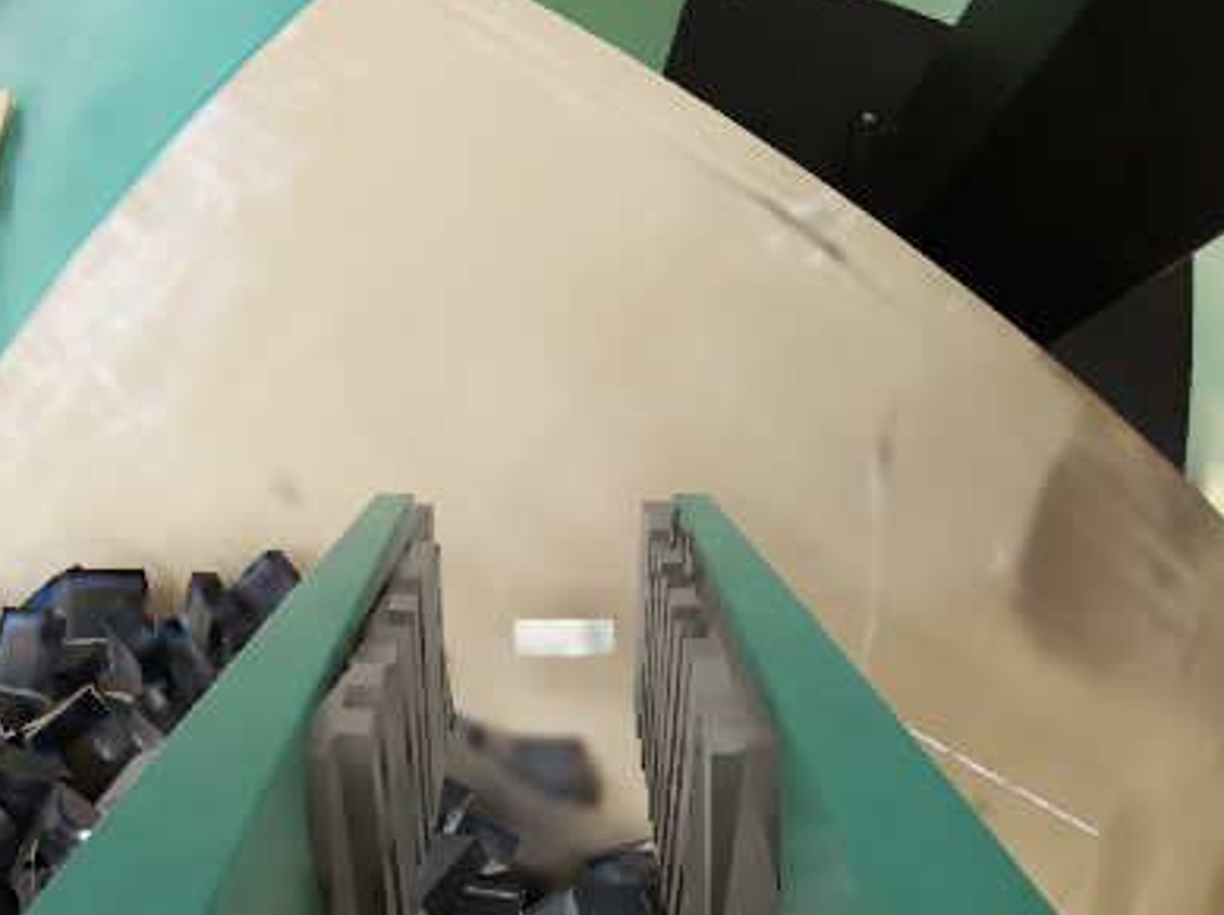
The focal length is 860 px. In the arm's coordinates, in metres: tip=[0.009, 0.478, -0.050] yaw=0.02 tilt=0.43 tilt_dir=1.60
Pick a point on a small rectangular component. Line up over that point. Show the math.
Small rectangular component: pixel (527, 633)
Going straight down, the gripper lands at: (544, 609)
Error right in the picture ≈ -0.002 m
Error up in the picture ≈ -0.003 m
Picture right, in the arm's axes = (cos(yaw), sin(yaw)) = (cos(0.02), sin(0.02)) = (1.000, 0.020)
Picture up, in the arm's axes = (-sin(yaw), cos(yaw)) = (-0.020, 1.000)
Move = error right * picture right + error up * picture up = -0.002 * (1.000, 0.020) + (-0.003) * (-0.020, 1.000) = (-0.002, -0.003) m
New position = tip + move = (0.009, 0.478) + (-0.002, -0.003) = (0.007, 0.475) m
Distance to move = sqrt((-0.002)^2 + (-0.003)^2) = 0.004 m
Lined up already (within 0.02 m)? 0.004 < 0.02, so yes
